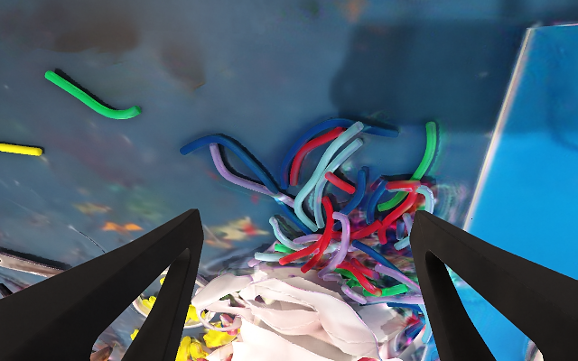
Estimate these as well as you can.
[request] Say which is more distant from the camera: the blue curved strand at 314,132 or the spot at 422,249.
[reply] the blue curved strand at 314,132
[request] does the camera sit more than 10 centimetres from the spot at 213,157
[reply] yes
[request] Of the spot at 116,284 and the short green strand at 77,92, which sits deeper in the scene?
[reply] the short green strand at 77,92
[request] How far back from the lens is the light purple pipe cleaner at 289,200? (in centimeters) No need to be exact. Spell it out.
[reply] twenty-six centimetres
